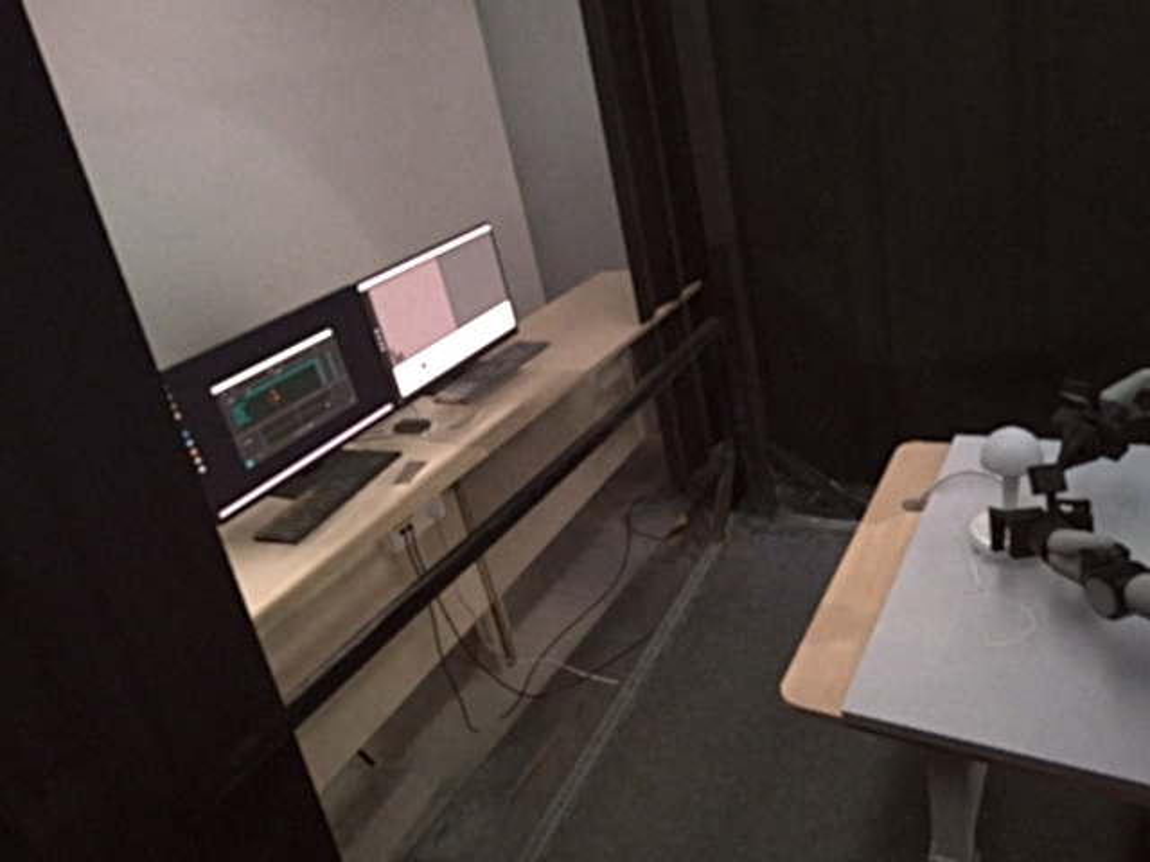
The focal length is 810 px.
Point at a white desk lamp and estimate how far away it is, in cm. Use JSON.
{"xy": [1016, 448], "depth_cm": 121.4}
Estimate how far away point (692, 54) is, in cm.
209.6
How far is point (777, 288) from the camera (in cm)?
260.7
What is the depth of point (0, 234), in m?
0.908
